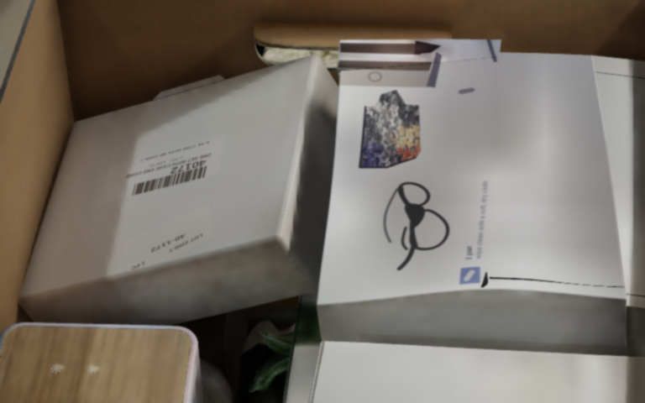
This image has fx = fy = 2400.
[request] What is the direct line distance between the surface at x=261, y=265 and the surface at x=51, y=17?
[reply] Close to 0.19 meters.
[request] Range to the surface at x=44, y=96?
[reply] Its depth is about 1.23 meters.
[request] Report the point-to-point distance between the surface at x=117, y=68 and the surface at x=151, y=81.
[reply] Roughly 0.02 meters.
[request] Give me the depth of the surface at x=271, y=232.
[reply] Estimated at 1.14 meters.
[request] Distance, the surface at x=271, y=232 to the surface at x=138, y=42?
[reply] Estimated: 0.17 meters.
